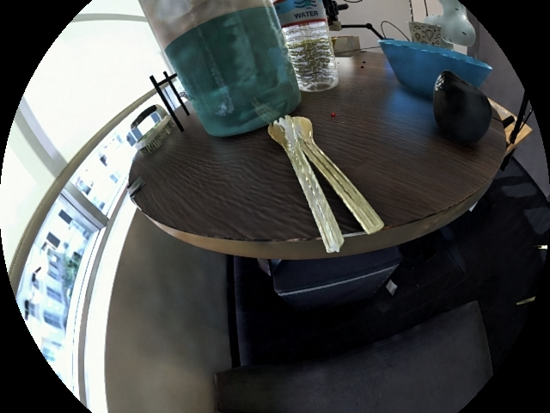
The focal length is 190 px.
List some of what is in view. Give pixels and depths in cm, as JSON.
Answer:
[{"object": "fork", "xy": [278, 133], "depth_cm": 14.8}, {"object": "long beige utensil", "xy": [348, 195], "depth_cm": 10.0}, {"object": "black stand", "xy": [151, 77], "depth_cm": 19.3}, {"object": "scrub brush", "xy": [163, 126], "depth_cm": 27.8}]

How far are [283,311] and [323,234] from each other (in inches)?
41.83

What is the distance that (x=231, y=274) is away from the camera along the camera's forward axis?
1173 millimetres

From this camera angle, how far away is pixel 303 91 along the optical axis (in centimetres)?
24.0

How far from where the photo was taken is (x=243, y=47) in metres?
0.123

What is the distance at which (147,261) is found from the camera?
0.534 m

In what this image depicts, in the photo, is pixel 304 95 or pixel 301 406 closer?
pixel 304 95

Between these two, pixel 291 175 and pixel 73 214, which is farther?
pixel 73 214

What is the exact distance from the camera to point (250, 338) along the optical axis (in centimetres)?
91.0

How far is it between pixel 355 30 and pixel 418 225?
2.066m

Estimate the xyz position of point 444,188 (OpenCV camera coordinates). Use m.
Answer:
(0.108, -0.012, 0.086)

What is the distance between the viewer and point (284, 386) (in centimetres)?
46.6

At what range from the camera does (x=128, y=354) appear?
0.295 meters

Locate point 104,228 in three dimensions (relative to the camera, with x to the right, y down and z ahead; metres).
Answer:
(-0.640, 0.082, 0.506)

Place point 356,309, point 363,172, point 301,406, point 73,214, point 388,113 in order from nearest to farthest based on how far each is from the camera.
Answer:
point 363,172 < point 388,113 < point 301,406 < point 73,214 < point 356,309

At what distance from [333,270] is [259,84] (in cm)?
47.3

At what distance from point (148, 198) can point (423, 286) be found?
50.07 inches

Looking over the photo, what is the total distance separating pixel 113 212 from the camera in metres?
0.557
